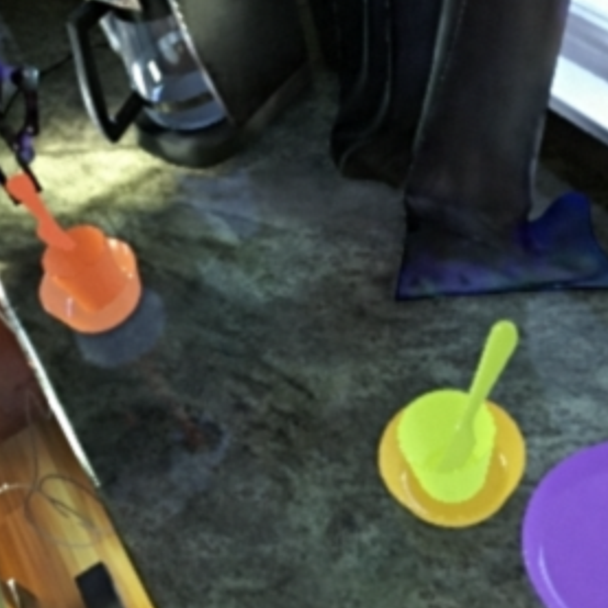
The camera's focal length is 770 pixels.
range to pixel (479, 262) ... 82.7 cm
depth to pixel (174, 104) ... 99.5 cm
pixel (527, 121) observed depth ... 68.8 cm
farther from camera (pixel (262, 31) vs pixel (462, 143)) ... Pixel (262, 31)
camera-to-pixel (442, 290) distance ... 82.0 cm
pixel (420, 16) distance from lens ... 88.2 cm
